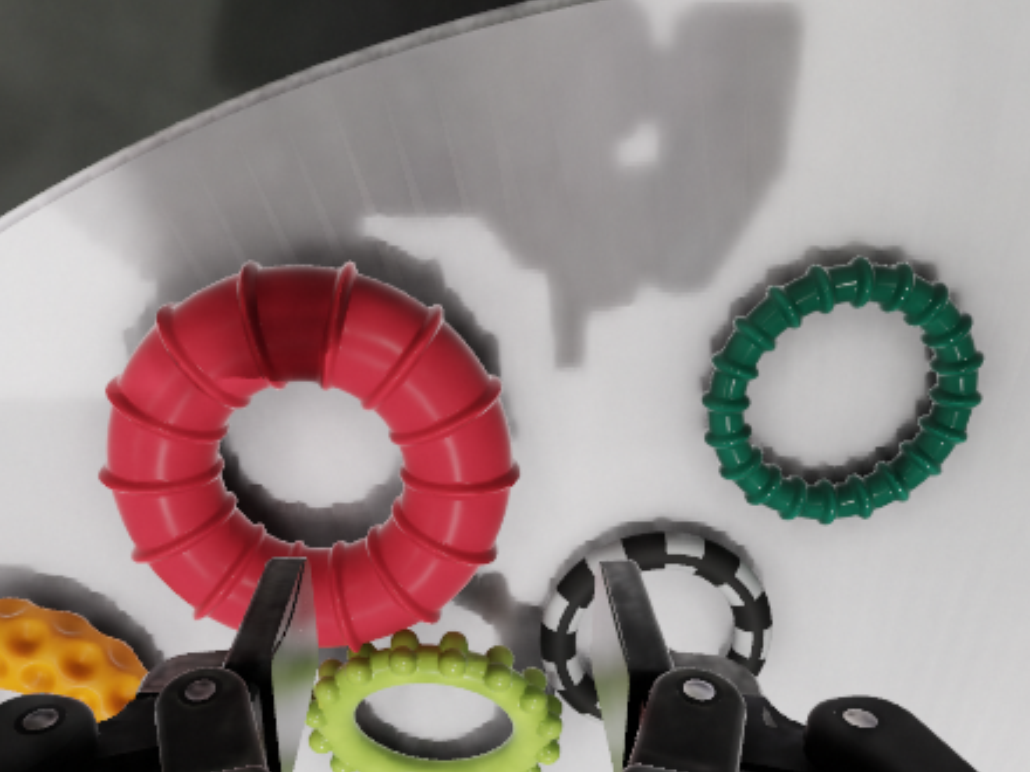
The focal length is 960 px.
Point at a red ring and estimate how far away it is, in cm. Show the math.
Location: (230, 555)
Edges: (110, 409), (509, 489)
Size in pixels = sqrt((509 - 110)**2 + (489 - 409)**2) = 407 px
Actual size ~ 8.8 cm
Depth = focal length * actual size / size in pixels = 960 * 8.8 / 407 = 20.8 cm
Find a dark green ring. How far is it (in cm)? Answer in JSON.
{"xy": [825, 504], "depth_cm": 22.9}
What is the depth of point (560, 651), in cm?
24.8
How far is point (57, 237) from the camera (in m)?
0.214
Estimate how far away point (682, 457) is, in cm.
23.6
